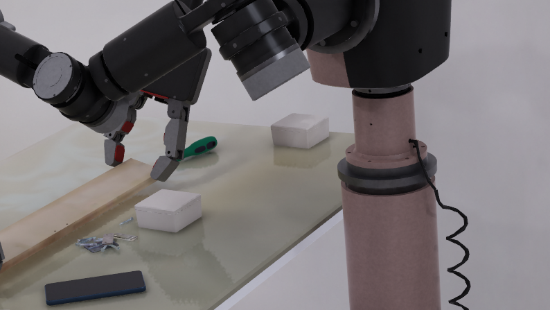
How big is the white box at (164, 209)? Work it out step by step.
True size ≈ 12.3 cm
Edge pixels: (134, 206), (201, 214)
Size in pixels = √((201 − 134)² + (214 − 206)²) = 67 px
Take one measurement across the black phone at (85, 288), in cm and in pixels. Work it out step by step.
True size ≈ 15.9 cm
Edge pixels: (45, 295), (143, 280)
Size in pixels = √((143 − 45)² + (295 − 280)²) = 99 px
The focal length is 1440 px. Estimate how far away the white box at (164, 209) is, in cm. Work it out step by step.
Depth = focal length × true size ÷ size in pixels = 1440 × 12.3 ÷ 67 = 264.4 cm
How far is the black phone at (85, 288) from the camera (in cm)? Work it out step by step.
Depth = focal length × true size ÷ size in pixels = 1440 × 15.9 ÷ 99 = 231.3 cm
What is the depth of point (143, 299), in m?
2.256
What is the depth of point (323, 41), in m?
2.152
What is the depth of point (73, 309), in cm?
224.8
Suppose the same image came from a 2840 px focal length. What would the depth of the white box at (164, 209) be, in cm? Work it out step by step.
Depth = focal length × true size ÷ size in pixels = 2840 × 12.3 ÷ 67 = 521.4 cm
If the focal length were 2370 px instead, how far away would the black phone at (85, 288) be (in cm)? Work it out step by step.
Depth = focal length × true size ÷ size in pixels = 2370 × 15.9 ÷ 99 = 380.6 cm
